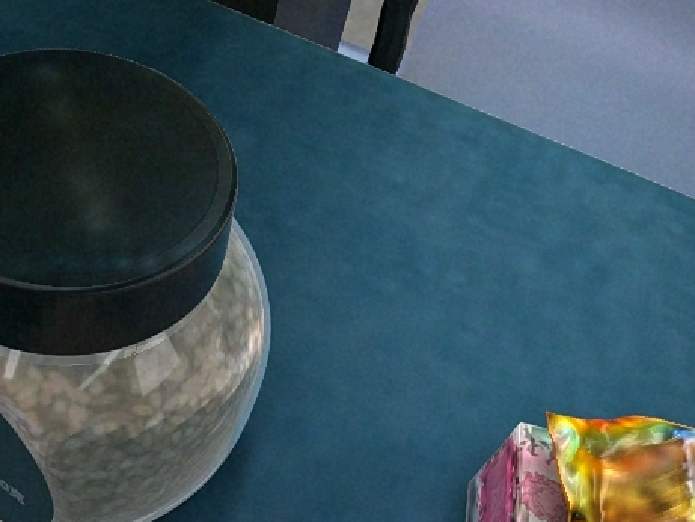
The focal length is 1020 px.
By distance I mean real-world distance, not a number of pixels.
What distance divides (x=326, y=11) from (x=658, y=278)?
0.275 metres

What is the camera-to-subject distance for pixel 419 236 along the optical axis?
34.4 cm

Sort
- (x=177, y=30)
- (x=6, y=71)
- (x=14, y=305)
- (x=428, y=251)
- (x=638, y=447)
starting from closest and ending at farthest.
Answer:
(x=14, y=305) → (x=6, y=71) → (x=638, y=447) → (x=428, y=251) → (x=177, y=30)

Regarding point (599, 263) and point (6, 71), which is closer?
point (6, 71)

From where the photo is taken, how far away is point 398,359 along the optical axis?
0.310 meters

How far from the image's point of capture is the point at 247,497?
0.889 ft

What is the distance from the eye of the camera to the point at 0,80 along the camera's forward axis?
0.204m

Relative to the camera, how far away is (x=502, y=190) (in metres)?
0.367

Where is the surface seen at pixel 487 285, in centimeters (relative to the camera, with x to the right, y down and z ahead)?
(4.6, 0.8, 33.7)

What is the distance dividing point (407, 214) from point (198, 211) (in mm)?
162

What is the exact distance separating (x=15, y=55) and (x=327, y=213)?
0.485ft

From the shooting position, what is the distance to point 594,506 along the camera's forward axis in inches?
9.08

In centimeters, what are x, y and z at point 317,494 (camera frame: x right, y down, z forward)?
(-0.8, 6.3, 27.6)

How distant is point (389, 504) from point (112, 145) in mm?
132

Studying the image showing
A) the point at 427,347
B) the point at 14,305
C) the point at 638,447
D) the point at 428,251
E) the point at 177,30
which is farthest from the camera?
the point at 177,30

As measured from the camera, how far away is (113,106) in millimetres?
207

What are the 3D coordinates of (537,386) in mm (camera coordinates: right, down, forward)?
(59, 39, 316)

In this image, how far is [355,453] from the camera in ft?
0.941

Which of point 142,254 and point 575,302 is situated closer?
point 142,254

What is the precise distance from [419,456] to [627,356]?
0.085 m

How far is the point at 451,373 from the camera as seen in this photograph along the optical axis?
12.26 inches

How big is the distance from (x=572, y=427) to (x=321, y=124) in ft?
0.562

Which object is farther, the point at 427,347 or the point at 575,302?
the point at 575,302
